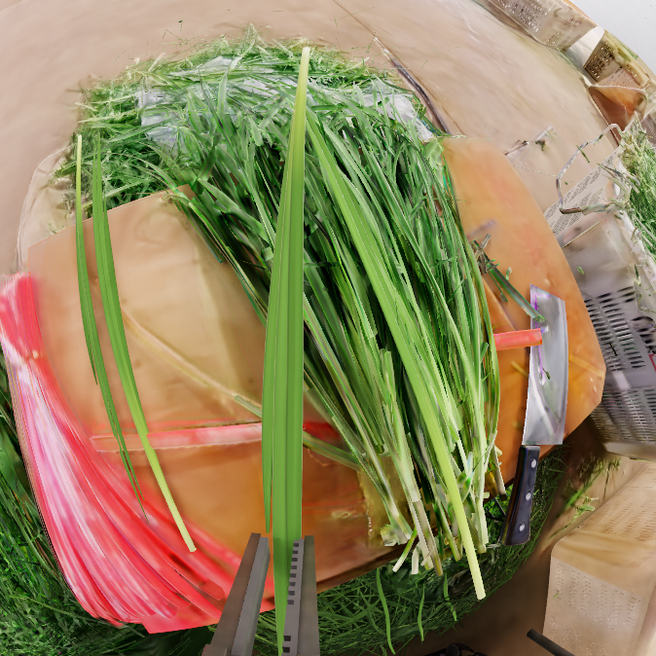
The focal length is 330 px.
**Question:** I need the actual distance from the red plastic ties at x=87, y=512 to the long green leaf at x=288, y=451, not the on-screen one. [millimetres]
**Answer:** 208

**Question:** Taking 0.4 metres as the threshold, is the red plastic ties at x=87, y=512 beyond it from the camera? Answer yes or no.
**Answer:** no

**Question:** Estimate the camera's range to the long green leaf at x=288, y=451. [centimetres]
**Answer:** 11.4

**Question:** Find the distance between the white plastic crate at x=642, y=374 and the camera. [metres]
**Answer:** 0.403

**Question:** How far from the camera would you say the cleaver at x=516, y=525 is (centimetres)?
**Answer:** 23.5

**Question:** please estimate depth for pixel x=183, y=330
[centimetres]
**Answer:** 23.9

